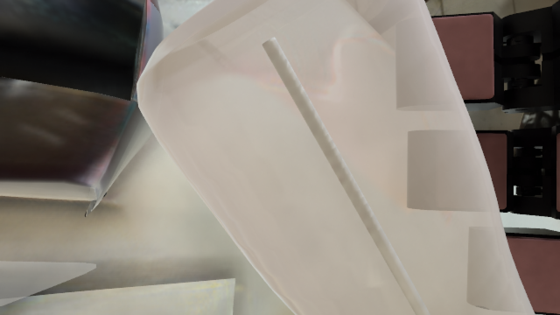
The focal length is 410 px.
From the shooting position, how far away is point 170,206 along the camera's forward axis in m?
0.177

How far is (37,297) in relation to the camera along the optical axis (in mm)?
142

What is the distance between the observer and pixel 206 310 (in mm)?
157

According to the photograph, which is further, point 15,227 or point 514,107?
point 15,227

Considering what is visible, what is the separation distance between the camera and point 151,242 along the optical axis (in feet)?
0.570

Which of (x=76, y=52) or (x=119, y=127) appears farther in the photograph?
(x=76, y=52)

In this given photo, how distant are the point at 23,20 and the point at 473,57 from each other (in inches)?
5.26

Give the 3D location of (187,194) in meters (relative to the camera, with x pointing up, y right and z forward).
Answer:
(-0.016, -0.040, 0.180)

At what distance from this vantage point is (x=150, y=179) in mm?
174

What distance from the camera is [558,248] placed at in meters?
0.132

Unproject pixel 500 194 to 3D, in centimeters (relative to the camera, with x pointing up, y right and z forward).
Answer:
(-1.1, 6.8, 12.7)

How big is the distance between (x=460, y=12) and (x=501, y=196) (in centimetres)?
135.2

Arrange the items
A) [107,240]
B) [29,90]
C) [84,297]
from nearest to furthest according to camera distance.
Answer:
[29,90], [84,297], [107,240]

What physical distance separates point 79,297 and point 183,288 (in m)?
0.036

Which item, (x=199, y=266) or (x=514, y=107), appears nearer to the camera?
(x=514, y=107)

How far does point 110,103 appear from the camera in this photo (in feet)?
0.323

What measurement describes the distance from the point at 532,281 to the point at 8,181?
15.3cm

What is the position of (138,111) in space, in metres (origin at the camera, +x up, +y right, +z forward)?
(0.012, -0.036, 0.106)

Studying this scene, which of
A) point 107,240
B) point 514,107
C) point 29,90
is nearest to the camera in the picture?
point 29,90

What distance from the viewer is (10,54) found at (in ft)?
0.476

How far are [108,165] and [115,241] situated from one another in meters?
0.076

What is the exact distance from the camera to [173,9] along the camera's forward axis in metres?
0.179
